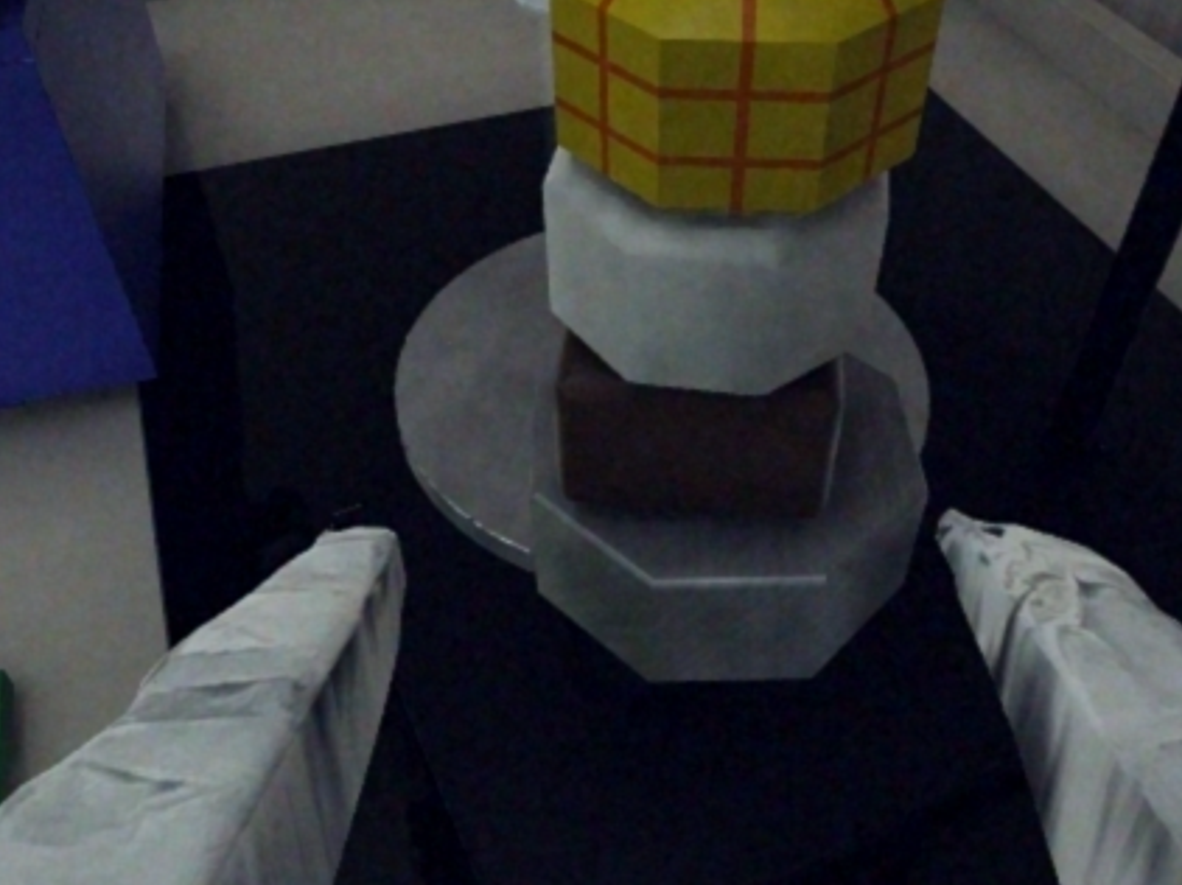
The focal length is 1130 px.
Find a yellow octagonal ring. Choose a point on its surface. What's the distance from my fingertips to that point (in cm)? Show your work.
Where the fingertips would meet: at (678, 563), depth ≈ 10.3 cm
Yellow octagonal ring: at (827, 110), depth ≈ 7.7 cm
Forward = object depth - fingertip depth = 7.7 - 10.3 = -2.6 cm
Right of the fingertips ≈ 0.9 cm
Down from the fingertips ≈ -3.4 cm
Distance = sqrt(forward^2 + right^2 + down^2) = sqrt((-2.6)^2 + 0.9^2 + (-3.4)^2) = 4.4 cm
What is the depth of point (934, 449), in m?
0.34
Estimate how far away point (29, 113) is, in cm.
29.2
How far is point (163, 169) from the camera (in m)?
0.46
